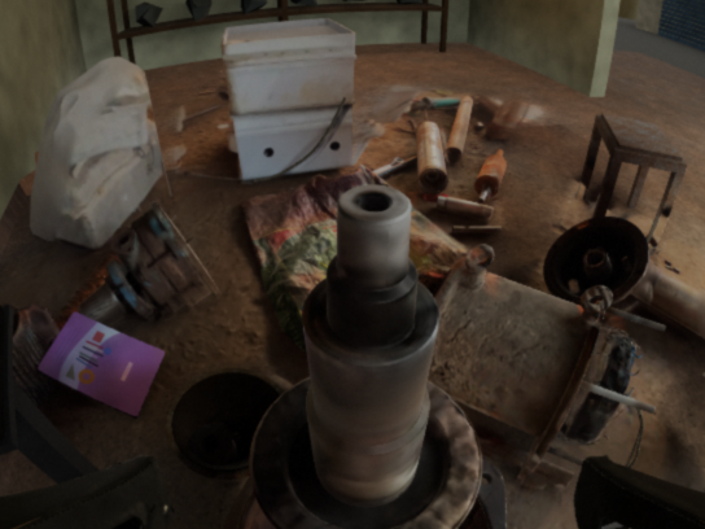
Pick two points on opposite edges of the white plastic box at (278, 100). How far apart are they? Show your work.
Actual span ≈ 41.1 cm
Edges: (229, 105), (353, 93)
Span in pixels = √((353 - 229)² + (105 - 93)²) = 125 px
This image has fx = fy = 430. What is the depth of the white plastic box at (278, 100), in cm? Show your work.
Depth = focal length × actual span / span in pixels = 430 × 41.1 / 125 = 141.4 cm
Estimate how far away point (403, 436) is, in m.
0.125
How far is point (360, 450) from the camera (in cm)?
12.0
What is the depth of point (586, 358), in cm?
46.4
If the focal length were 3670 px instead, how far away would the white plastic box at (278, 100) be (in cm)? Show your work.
Depth = focal length × actual span / span in pixels = 3670 × 41.1 / 125 = 1206.7 cm
